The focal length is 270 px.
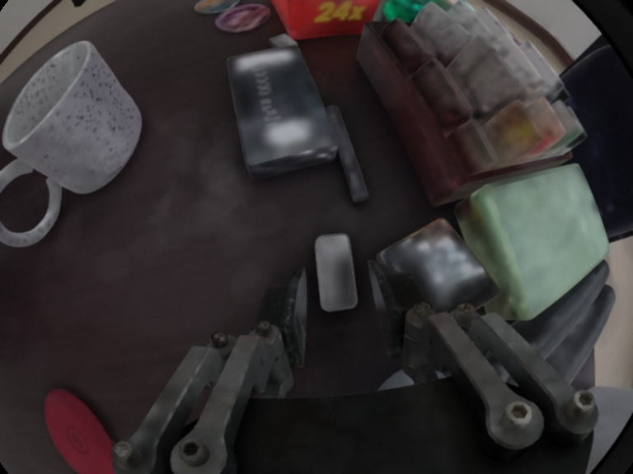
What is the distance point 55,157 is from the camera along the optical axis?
0.104 meters

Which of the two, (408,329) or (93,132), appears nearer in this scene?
(408,329)

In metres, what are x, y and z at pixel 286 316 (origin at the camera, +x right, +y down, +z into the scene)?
(-0.010, 0.026, 0.085)

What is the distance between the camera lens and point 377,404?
4.6 centimetres

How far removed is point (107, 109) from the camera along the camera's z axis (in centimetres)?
12.2

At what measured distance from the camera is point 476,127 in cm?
12.5

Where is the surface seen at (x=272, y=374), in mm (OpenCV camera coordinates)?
(-13, 41, 73)

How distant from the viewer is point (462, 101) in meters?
0.127

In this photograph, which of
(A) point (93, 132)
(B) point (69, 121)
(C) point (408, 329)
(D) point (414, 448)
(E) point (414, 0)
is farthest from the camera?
(E) point (414, 0)

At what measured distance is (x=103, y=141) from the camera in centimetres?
13.0

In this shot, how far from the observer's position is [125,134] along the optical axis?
0.486ft

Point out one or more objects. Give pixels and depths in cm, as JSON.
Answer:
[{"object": "purple coaster", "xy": [249, 18], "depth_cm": 20.5}, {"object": "eraser", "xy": [335, 255], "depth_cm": 14.4}, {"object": "white speckled mug", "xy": [62, 100], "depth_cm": 8.5}, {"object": "dark grey box", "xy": [291, 141], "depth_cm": 15.2}, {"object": "reddish-brown tray", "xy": [425, 147], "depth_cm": 15.1}]

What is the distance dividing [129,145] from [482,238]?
9.83 inches

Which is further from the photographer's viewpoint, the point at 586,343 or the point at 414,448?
the point at 586,343

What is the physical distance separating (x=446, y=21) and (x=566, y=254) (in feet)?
0.590

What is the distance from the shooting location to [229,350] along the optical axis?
0.069 m

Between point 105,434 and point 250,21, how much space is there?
0.382 metres
